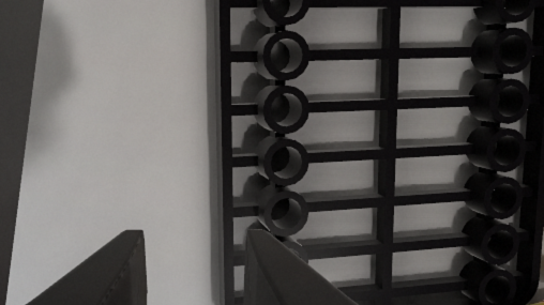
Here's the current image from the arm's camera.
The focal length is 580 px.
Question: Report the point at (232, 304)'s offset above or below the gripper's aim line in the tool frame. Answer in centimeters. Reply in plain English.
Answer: Shift 6.1 centimeters down.

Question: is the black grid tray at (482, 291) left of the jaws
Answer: no

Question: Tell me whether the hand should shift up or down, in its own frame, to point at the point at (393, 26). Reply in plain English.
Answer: Move up.

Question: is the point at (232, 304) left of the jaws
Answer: no

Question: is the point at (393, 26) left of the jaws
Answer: no

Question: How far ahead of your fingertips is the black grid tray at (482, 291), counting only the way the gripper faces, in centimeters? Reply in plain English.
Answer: Roughly 7.1 centimeters ahead of the tips.

